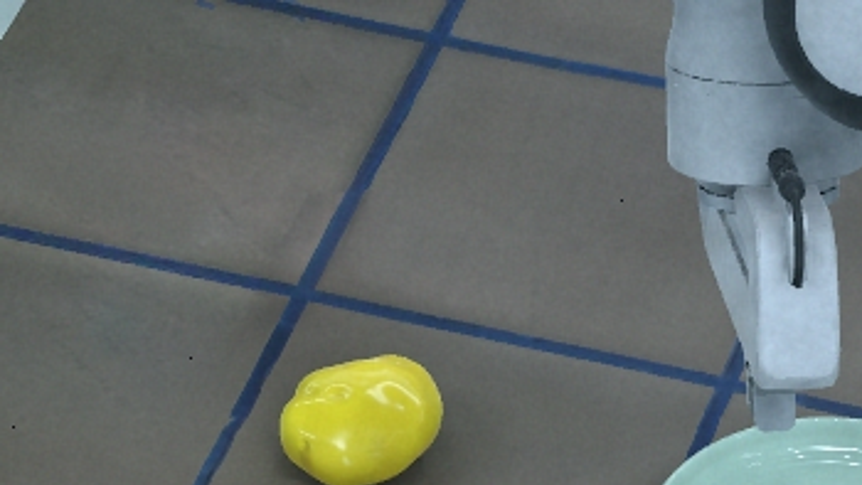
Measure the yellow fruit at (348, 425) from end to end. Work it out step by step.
Actual size ≈ 8.6 cm
Edge pixels: (281, 443), (440, 403)
Apparent size = √((440 − 281)² + (443 − 403)²) = 164 px
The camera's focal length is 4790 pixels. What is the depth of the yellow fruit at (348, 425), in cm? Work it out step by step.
Depth = focal length × actual size ÷ apparent size = 4790 × 8.6 ÷ 164 = 251.2 cm
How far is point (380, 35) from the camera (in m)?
2.77
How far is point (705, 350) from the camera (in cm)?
257.1
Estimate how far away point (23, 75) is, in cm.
272.8
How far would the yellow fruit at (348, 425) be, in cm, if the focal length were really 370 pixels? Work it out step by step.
Depth = focal length × actual size ÷ apparent size = 370 × 8.6 ÷ 164 = 19.4 cm
